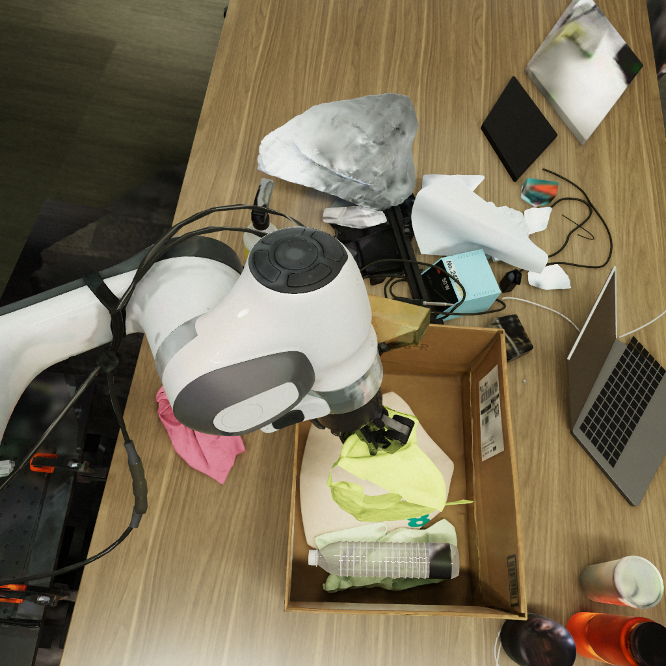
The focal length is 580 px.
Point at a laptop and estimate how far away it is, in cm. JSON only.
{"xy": [599, 412], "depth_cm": 123.8}
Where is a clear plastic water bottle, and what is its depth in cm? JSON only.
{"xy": [447, 562], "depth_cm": 100.6}
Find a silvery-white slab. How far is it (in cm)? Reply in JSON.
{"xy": [569, 60], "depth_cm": 161.8}
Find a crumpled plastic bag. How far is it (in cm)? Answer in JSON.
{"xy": [352, 143], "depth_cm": 117.6}
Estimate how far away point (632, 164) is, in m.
1.527
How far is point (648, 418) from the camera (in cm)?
124.2
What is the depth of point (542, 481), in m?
1.190
